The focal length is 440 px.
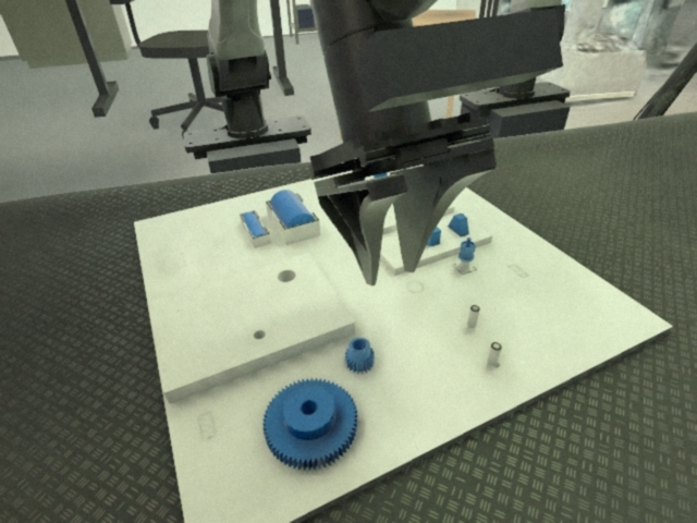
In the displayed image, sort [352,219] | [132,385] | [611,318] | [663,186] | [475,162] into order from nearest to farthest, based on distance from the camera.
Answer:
[475,162] < [352,219] < [132,385] < [611,318] < [663,186]

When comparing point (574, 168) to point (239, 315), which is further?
point (574, 168)

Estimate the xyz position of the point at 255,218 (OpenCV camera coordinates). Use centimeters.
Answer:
(-10.2, -4.7, 48.2)

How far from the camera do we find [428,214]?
0.294 m

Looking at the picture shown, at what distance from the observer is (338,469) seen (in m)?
0.272

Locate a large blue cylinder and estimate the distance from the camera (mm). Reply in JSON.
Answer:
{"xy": [283, 205], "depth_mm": 469}

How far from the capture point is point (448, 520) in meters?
0.255

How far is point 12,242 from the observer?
496mm

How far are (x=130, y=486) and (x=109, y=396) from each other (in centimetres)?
7.9

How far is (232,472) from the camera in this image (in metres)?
0.273

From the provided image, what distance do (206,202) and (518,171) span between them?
0.416 meters

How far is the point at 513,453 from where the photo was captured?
28.5 centimetres

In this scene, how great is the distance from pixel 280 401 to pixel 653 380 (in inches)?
10.82

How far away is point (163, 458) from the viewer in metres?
0.290

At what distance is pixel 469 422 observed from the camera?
0.968ft

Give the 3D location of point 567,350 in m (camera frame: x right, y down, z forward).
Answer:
(0.171, 0.069, 0.341)

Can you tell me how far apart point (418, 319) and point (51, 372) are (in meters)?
0.299

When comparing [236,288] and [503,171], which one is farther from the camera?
[503,171]
